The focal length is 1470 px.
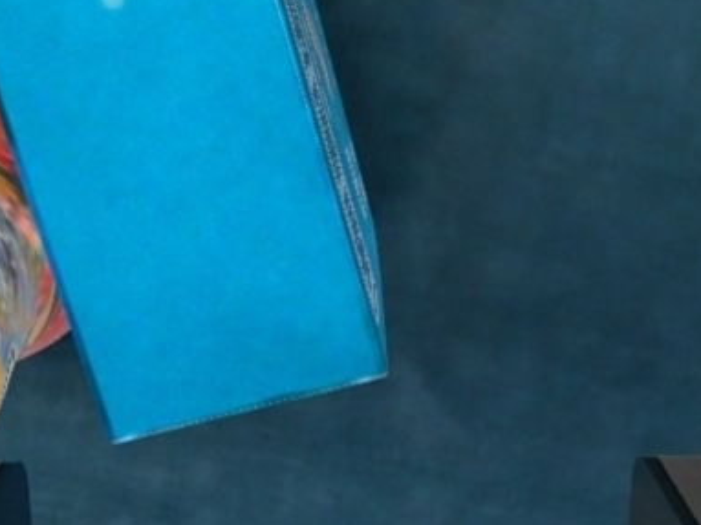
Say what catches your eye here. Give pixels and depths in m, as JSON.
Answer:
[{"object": "blue box", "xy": [96, 24], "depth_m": 0.259}]

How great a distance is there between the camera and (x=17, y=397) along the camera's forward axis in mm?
420

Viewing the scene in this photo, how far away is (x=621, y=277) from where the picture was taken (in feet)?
1.352

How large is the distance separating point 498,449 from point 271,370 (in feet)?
0.537

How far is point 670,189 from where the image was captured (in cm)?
40.6

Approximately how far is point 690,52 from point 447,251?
8.4 cm

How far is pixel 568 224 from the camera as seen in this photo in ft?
1.340

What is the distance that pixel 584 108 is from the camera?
40.1 centimetres

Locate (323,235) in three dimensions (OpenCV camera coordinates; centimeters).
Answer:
(-0.5, -0.5, 26.9)

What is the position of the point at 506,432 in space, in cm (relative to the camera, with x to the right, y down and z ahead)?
(4.5, 4.9, 42.3)

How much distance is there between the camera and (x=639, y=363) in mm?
418

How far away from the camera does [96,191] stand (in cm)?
26.6

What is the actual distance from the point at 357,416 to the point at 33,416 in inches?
3.68

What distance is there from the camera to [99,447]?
0.424 meters

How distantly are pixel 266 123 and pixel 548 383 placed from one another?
18.2cm
